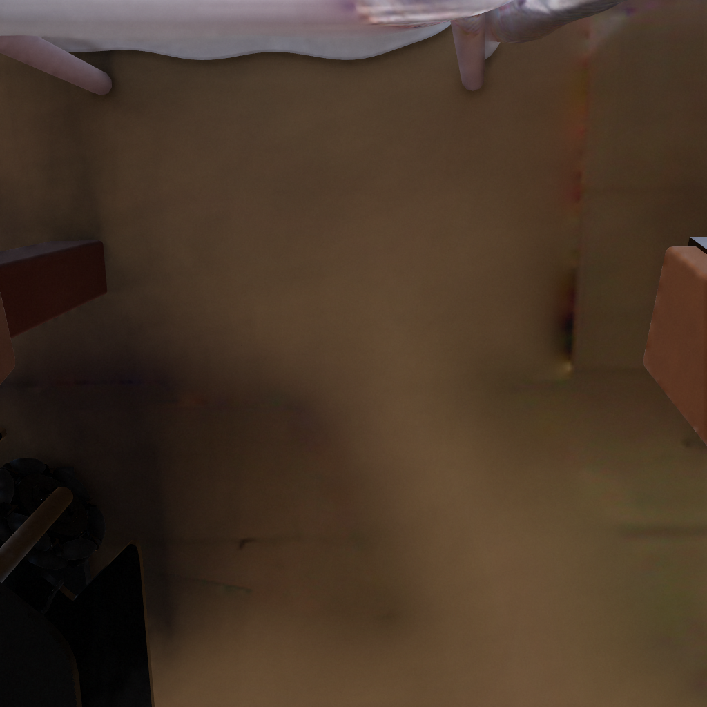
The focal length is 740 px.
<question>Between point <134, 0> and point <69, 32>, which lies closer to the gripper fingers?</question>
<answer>point <134, 0></answer>
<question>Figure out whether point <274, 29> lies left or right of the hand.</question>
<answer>left</answer>
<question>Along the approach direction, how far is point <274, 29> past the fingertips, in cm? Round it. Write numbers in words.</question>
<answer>thirty-eight centimetres</answer>
